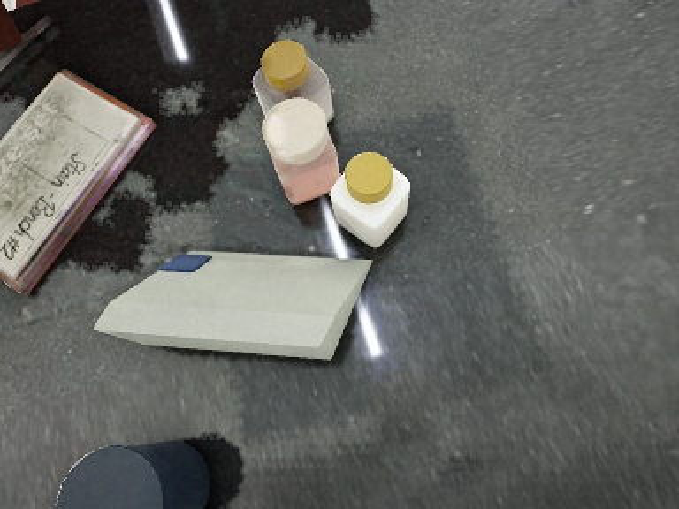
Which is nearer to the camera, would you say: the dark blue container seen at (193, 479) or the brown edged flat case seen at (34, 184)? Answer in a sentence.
The dark blue container is nearer.

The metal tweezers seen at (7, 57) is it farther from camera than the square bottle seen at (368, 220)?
Yes.

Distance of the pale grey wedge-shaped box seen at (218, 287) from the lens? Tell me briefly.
12.1 inches from the camera.

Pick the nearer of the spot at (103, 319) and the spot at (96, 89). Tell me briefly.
The spot at (103, 319).

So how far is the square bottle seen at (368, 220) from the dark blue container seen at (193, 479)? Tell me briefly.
About 6.9 inches.

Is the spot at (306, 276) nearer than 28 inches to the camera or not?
Yes.

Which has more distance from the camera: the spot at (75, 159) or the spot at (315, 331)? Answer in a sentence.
The farther one is the spot at (75, 159).

